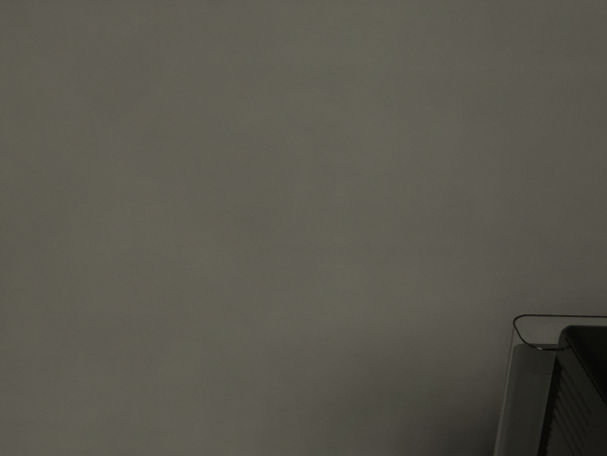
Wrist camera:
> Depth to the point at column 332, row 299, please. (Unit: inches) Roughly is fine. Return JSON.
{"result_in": 19}
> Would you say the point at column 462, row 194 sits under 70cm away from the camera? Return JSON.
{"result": true}
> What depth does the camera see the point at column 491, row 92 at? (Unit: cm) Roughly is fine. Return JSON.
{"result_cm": 43}
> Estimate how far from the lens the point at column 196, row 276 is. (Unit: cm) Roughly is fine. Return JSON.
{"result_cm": 48}
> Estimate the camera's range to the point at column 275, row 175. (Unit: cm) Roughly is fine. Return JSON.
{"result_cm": 45}
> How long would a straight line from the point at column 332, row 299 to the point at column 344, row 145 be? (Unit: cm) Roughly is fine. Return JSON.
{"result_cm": 10}
